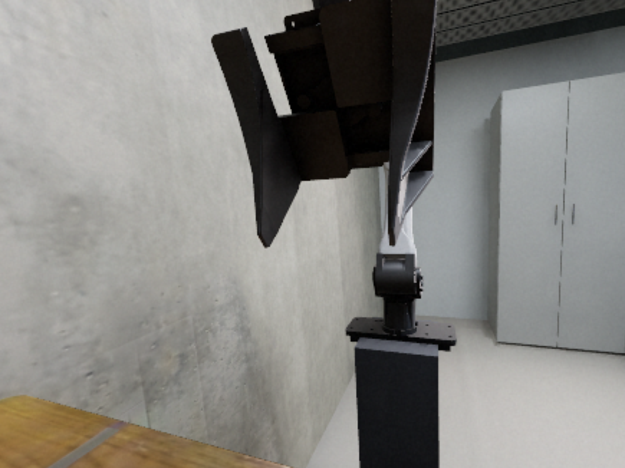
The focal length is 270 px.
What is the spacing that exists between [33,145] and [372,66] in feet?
1.820

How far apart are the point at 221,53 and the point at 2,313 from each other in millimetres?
510

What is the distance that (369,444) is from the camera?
458 millimetres

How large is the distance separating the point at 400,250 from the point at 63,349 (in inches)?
22.30

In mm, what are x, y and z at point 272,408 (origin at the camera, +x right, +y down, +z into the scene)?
(-110, 617, 970)

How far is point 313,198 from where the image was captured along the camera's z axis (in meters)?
1.333

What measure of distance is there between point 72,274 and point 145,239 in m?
0.132

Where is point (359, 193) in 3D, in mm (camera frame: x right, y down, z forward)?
(425, -309, 2045)

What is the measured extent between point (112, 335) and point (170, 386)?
184 mm

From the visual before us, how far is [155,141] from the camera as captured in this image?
66.2 centimetres

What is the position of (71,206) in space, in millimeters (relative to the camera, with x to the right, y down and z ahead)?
(-376, -43, 529)

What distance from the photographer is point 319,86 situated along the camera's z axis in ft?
0.618

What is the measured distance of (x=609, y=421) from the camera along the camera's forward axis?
3.477ft

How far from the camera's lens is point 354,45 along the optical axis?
15.4cm

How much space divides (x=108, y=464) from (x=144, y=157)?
1.738ft

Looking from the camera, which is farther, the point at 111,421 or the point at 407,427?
the point at 407,427

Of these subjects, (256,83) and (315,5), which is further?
(315,5)

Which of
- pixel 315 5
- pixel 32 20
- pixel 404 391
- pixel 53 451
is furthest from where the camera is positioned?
pixel 32 20

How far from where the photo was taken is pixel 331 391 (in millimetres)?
1422

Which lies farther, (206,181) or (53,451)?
(206,181)

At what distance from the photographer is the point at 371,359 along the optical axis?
44.2cm

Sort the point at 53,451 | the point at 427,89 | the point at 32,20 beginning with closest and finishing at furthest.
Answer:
the point at 427,89 < the point at 53,451 < the point at 32,20

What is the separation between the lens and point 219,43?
167mm
